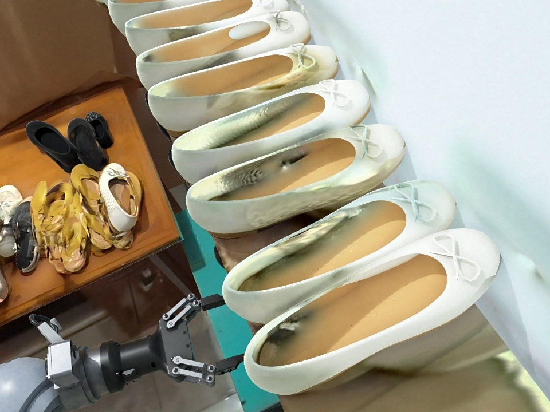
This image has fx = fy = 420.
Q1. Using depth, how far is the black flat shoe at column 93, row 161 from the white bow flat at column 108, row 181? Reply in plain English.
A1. From the black flat shoe at column 93, row 161 to the white bow flat at column 108, row 181 it is 0.123m.

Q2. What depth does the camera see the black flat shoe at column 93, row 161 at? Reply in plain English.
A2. The distance between the lens and the black flat shoe at column 93, row 161 is 1.296m.

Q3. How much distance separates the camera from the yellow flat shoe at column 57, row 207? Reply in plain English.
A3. Measured from the camera, the yellow flat shoe at column 57, row 207 is 1.238m away.

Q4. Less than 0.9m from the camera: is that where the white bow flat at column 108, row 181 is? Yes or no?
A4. No.

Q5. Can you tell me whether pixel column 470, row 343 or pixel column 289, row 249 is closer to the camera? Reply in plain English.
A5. Of pixel column 470, row 343 and pixel column 289, row 249, the one in front from the camera's view is pixel column 470, row 343.

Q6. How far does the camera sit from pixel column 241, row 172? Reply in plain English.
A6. Pixel column 241, row 172 has a depth from the camera of 0.473m.

